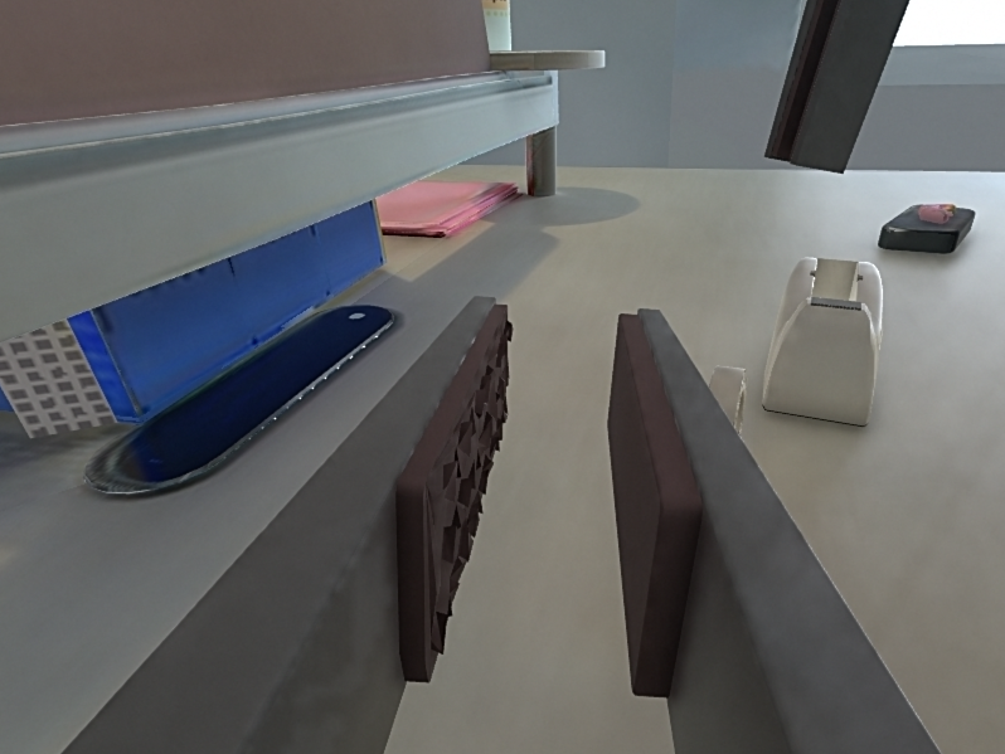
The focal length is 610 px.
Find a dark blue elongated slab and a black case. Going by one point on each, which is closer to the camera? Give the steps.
Dark blue elongated slab: at (265, 378), depth ≈ 33.2 cm
Black case: at (913, 238), depth ≈ 50.7 cm
Comparison: 33.2 < 50.7
Closer to the camera: dark blue elongated slab
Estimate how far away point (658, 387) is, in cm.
6.4
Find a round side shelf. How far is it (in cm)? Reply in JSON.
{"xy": [505, 58], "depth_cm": 55.3}
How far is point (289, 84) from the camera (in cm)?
30.8
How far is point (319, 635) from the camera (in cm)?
3.0
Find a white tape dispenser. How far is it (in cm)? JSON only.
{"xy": [823, 292], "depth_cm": 35.6}
